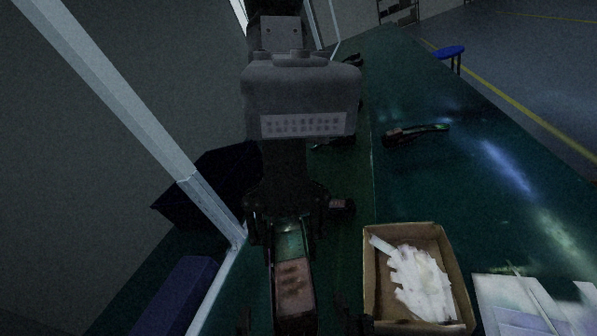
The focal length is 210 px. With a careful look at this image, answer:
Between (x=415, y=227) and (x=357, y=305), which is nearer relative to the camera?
(x=357, y=305)

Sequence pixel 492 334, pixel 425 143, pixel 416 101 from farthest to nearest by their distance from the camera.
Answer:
pixel 416 101 > pixel 425 143 > pixel 492 334

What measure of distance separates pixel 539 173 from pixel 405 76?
0.92 m

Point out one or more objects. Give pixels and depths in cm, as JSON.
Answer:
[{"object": "open brown cardboard box", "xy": [395, 315], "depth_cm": 34.7}, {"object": "large white sheet", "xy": [500, 288], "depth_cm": 32.8}, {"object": "purple case", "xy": [175, 307], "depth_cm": 47.9}]

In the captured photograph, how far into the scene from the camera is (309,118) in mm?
74

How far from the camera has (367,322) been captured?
5.70 inches

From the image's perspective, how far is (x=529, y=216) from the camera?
1.299 feet

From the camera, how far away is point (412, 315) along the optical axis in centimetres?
34.0

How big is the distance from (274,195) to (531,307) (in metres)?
0.41

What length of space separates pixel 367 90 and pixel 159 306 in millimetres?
1341

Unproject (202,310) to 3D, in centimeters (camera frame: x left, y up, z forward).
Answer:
(23.0, -34.2, 49.5)

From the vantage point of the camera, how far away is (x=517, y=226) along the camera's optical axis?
39.0cm

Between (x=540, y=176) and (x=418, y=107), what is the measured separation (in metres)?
0.49

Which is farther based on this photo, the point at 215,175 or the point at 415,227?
the point at 215,175

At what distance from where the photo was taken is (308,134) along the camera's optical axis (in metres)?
0.08

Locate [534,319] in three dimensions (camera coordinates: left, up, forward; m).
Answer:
(-0.330, -0.212, 0.288)

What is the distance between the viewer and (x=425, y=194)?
51.8 cm

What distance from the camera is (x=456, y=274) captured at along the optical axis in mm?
332
